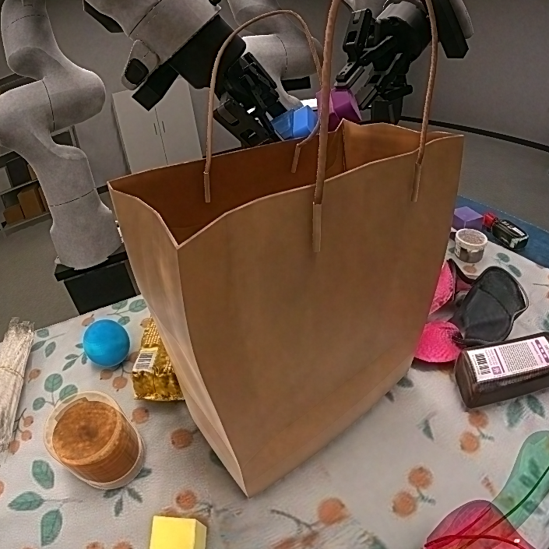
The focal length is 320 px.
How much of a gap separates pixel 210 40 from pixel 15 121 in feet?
1.349

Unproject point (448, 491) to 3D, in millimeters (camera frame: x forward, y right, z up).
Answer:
(213, 159, -195)

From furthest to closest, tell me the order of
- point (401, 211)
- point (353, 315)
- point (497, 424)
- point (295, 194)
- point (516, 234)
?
point (516, 234)
point (497, 424)
point (353, 315)
point (401, 211)
point (295, 194)

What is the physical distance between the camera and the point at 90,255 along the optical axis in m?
0.567

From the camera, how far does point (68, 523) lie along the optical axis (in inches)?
7.71

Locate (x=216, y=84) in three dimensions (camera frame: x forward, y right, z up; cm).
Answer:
(26.8, -5.3, 18.3)

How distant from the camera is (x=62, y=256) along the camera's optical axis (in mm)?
568

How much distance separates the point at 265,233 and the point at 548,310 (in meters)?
0.472

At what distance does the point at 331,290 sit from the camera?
0.534 ft

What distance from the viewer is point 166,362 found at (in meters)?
0.315

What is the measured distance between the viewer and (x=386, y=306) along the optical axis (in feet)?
0.710

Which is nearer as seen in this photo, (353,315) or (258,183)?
(353,315)

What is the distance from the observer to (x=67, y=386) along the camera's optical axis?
341mm

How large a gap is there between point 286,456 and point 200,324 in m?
0.179

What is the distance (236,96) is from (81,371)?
1.281ft

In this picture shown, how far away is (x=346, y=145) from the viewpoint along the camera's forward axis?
0.267m

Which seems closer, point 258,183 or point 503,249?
point 258,183
